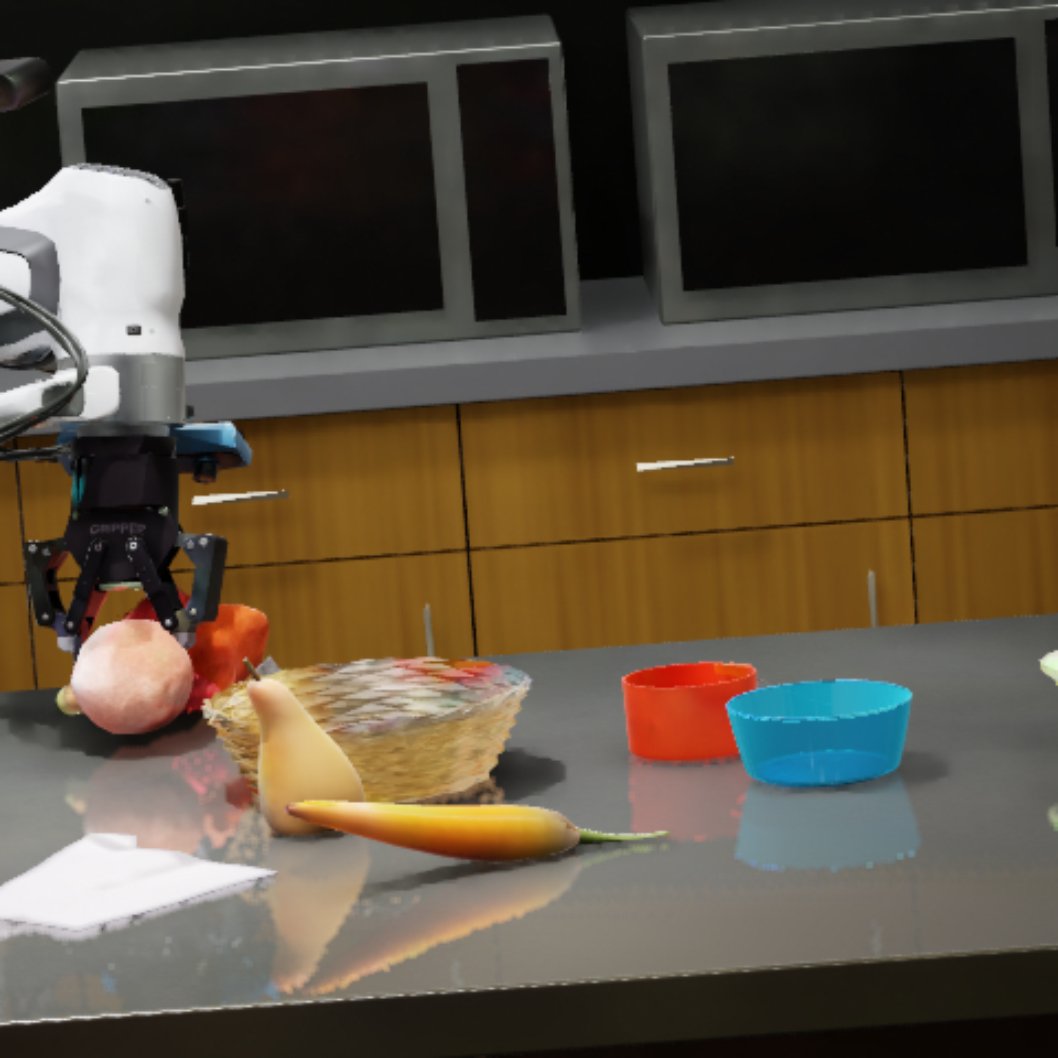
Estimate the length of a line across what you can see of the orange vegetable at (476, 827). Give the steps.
True span ≈ 3.2 cm
Edges: (476, 861), (477, 806)
Span in the image = √((477 − 476)² + (861 − 806)²) = 55 px
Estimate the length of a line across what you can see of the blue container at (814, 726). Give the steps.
True span ≈ 10.7 cm
Edges: (734, 733), (905, 733)
Span in the image = 905 − 734 = 171 px
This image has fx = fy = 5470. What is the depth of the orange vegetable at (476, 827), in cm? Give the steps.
Depth = focal length × true span / span in the image = 5470 × 3.2 / 55 = 318.3 cm
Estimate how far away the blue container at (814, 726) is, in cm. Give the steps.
Depth = focal length × true span / span in the image = 5470 × 10.7 / 171 = 342.3 cm
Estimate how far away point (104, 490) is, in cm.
366.7
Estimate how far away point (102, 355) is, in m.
3.66
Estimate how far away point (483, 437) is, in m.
5.50
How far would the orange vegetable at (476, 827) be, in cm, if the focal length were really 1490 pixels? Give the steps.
Depth = focal length × true span / span in the image = 1490 × 3.2 / 55 = 86.7 cm
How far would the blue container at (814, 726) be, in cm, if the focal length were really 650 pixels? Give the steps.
Depth = focal length × true span / span in the image = 650 × 10.7 / 171 = 40.7 cm
